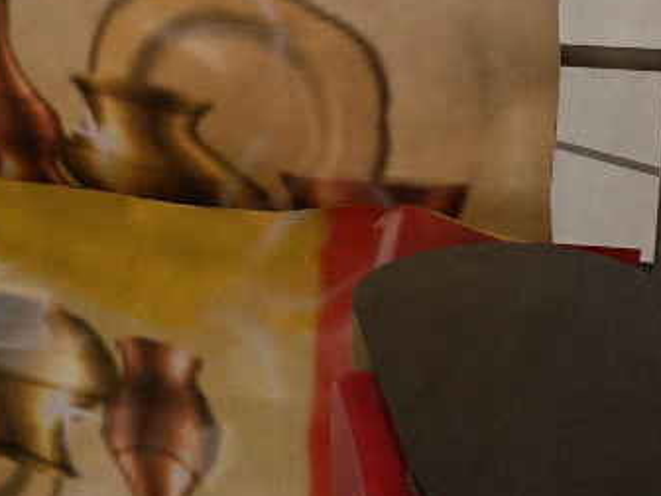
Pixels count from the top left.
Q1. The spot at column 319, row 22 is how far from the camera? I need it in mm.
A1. 148mm

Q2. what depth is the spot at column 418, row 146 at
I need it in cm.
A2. 15.6cm

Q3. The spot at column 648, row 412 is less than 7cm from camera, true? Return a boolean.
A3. False

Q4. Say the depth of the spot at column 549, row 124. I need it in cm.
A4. 15.2cm

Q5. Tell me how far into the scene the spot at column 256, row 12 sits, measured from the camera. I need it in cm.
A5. 15.0cm

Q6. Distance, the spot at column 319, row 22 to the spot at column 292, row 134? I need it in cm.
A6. 1.4cm

